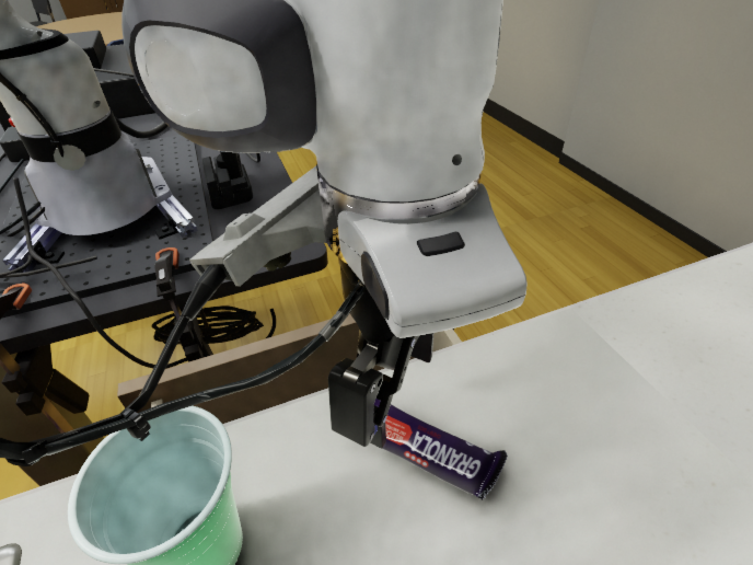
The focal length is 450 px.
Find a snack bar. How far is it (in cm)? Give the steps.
Pixel: (456, 470)
Opposite edges: (431, 473), (448, 432)
Span in the image = sqrt((448 - 431)^2 + (473 - 432)^2) = 44 px
Actual span: about 3.7 cm
Distance = focal length * actual span / span in the image = 450 * 3.7 / 44 = 37.8 cm
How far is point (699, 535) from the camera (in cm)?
33.3
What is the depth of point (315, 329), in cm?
56.8
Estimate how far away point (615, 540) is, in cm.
33.3
